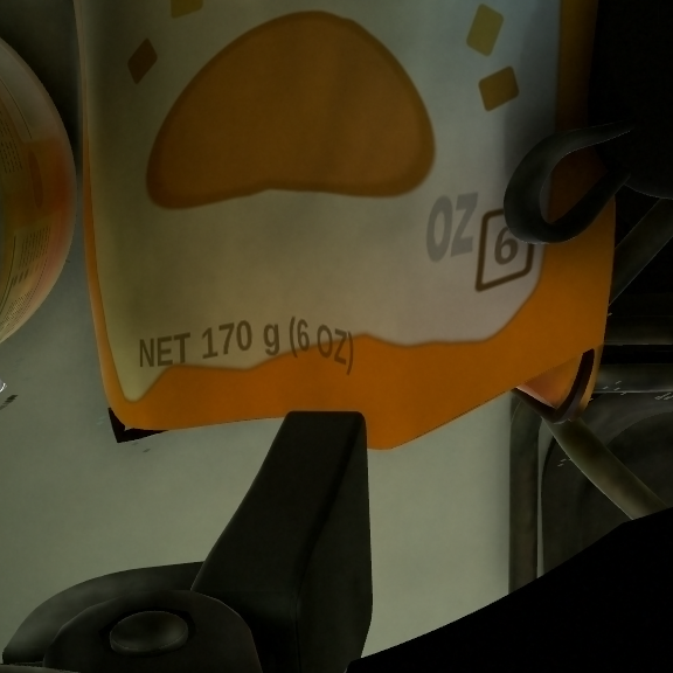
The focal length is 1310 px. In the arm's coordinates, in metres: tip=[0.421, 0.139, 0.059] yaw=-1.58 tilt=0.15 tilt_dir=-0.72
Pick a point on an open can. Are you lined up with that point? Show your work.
Open can: pixel (4, 160)
Going straight down, the gripper lands at: (527, 304)
Offset right in the image ≈ -0.090 m
Offset up in the image ≈ 0.023 m
Image right, in the arm's axes = (cos(yaw), sin(yaw)) = (cos(-1.58), sin(-1.58)) = (-0.009, -1.000)
Image up, in the arm's axes = (-sin(yaw), cos(yaw)) = (1.000, -0.009)
Move = offset right · image right + offset up · image up = -0.090 · (-0.009, -1.000) + 0.023 · (1.000, -0.009) = (0.024, 0.090) m
Target = tip + move = (0.421, 0.139) + (0.024, 0.090) = (0.445, 0.229) m
Length of the move = √(0.024² + 0.090²) = 0.093 m
Lined up (within 0.02 m)? 0.093 ≥ 0.02, so no
